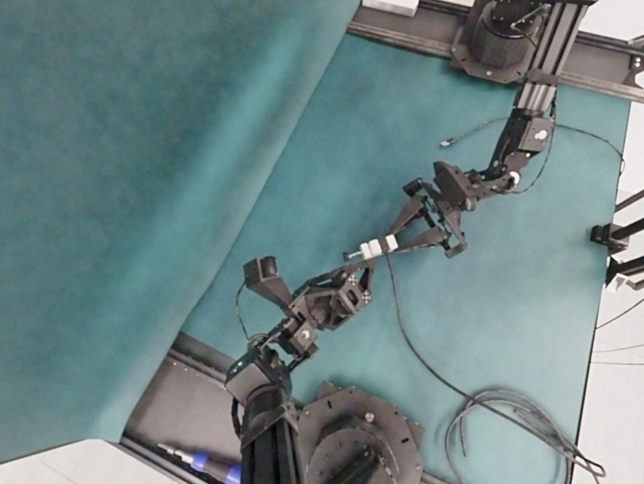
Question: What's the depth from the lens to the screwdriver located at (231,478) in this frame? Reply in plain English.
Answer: I'd say 513 mm.

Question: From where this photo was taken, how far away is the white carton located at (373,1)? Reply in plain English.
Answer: The depth is 880 mm.

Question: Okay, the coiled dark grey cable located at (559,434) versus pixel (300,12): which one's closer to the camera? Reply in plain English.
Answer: It's the coiled dark grey cable located at (559,434).

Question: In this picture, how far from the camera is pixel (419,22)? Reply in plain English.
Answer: I'd say 861 mm.

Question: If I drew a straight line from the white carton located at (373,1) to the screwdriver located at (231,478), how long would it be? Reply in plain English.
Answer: About 1123 mm.

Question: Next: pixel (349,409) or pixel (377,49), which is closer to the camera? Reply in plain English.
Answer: Pretty sure it's pixel (349,409).

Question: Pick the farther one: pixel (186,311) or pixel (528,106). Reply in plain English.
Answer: It's pixel (186,311).

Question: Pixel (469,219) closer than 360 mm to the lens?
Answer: nope

